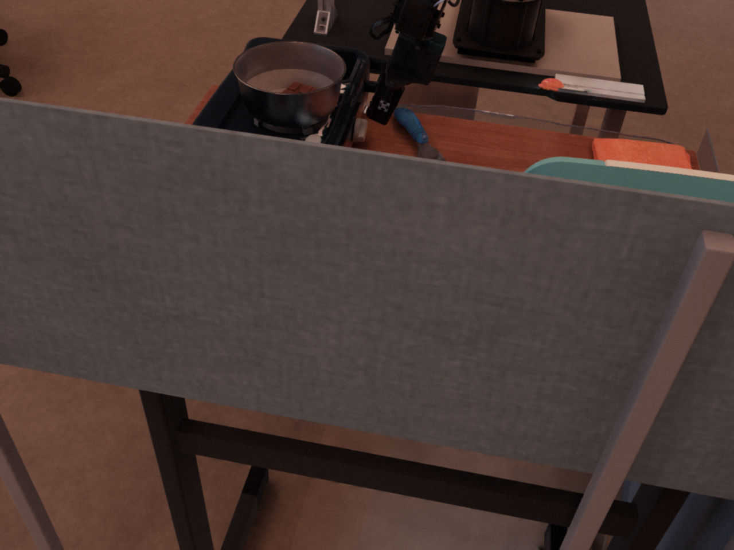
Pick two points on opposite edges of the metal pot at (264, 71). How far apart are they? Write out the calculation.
True size ≈ 10.4 cm
Opposite edges: (239, 84), (341, 84)
Size in pixels = 341 - 239 = 102 px
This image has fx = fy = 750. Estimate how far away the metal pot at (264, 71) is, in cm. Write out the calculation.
Distance = focal length × true size / size in pixels = 750 × 10.4 / 102 = 76.5 cm
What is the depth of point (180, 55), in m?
2.52
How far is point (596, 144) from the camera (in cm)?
86.1
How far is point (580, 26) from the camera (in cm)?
111.2
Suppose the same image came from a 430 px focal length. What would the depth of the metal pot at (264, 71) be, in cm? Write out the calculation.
Distance = focal length × true size / size in pixels = 430 × 10.4 / 102 = 43.8 cm
